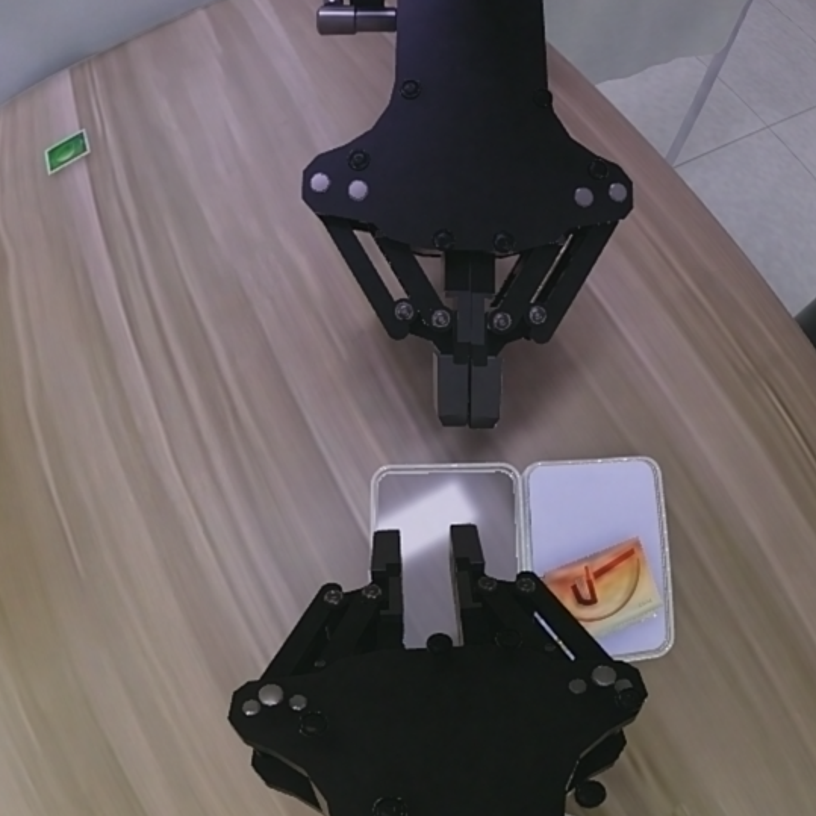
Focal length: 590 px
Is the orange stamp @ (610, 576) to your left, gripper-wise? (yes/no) No
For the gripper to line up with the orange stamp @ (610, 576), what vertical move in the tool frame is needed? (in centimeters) Roughly 3.4 centimetres down.
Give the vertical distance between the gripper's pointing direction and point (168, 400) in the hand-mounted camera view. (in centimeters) Point (168, 400) is 0.9 centimetres up.
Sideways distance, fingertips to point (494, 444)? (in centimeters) Roughly 3.1 centimetres right.
